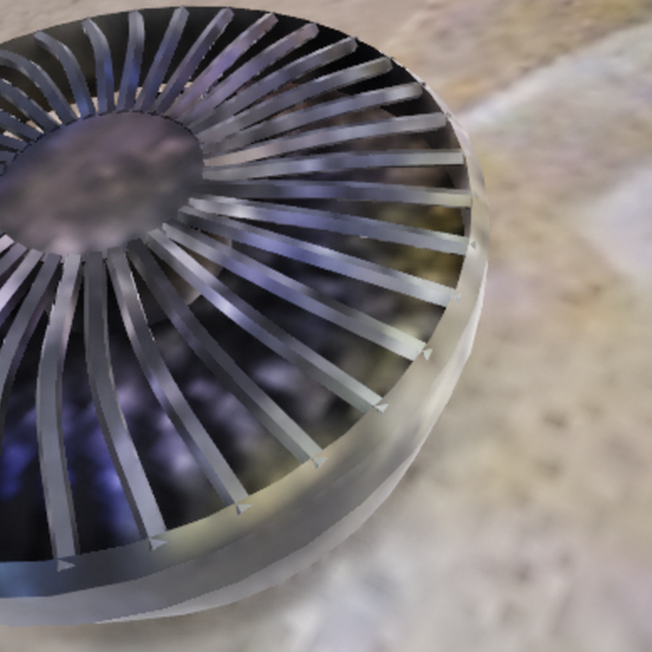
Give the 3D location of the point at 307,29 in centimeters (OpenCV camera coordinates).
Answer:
(-0.6, -10.0, 23.7)

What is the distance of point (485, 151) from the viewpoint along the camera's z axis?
30.2cm

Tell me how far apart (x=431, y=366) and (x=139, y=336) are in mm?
64

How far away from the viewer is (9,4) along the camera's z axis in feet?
1.724

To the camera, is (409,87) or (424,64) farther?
(424,64)

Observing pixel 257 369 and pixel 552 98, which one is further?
pixel 552 98

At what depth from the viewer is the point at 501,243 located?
26.6 cm

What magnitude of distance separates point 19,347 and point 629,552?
158mm

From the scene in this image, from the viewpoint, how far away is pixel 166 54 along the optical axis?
223mm

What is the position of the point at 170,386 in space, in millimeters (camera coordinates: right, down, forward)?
(-32, 12, 152)

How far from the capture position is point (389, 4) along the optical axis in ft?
1.333

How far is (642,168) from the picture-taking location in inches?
10.85

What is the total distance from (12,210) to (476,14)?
0.288 meters

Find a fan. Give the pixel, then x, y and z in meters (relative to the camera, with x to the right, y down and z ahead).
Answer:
(280, 374), at (-0.011, 0.012, 0.178)

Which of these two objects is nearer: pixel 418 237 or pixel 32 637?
pixel 418 237

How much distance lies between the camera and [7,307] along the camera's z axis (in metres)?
0.169

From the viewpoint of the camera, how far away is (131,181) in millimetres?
188

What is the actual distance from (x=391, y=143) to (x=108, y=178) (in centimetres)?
9.0
